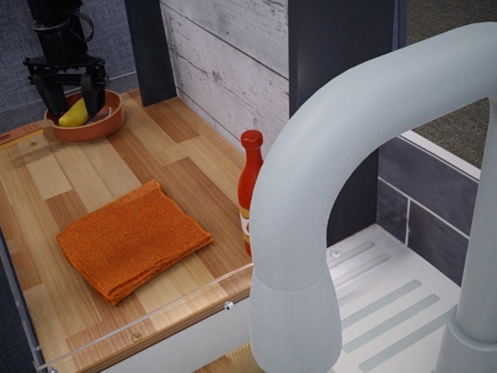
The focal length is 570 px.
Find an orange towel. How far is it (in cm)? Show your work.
Pixel: (109, 262)
Endpoints: (78, 272), (179, 207)
Apparent size = sqrt((179 - 78)^2 + (272 - 207)^2) = 120 px
Real size: about 10.3 cm
Distance = focal length * real size / apparent size = 570 * 10.3 / 120 = 48.9 cm
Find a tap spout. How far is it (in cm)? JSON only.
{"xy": [328, 124], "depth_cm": 16.6}
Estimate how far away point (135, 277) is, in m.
0.45
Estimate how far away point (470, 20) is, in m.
2.15
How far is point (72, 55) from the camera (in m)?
0.62
